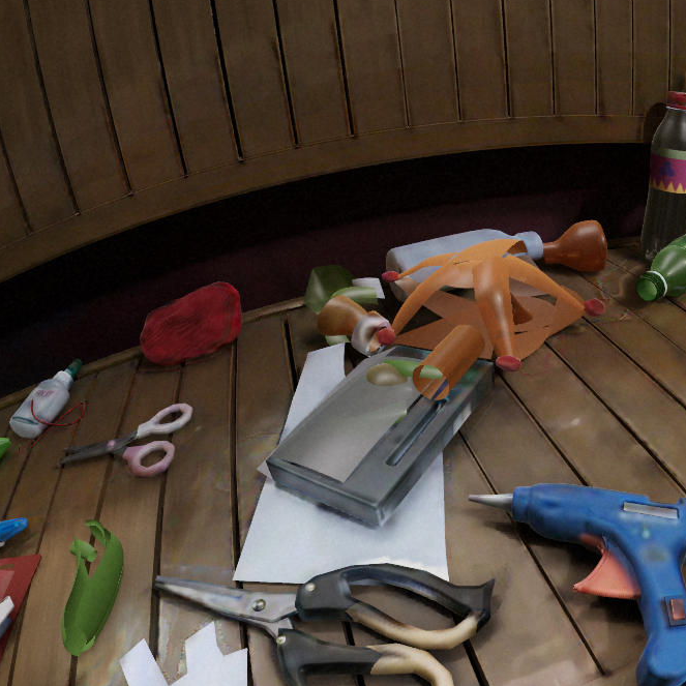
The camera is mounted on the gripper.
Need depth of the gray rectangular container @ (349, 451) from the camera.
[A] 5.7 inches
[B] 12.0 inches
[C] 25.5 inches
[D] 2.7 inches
[B]
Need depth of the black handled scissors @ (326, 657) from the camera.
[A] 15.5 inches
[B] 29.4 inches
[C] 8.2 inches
[C]
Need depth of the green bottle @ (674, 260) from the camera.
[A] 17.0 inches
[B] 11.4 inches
[A]
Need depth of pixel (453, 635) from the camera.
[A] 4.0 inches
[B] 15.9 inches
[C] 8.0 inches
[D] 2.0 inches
[C]
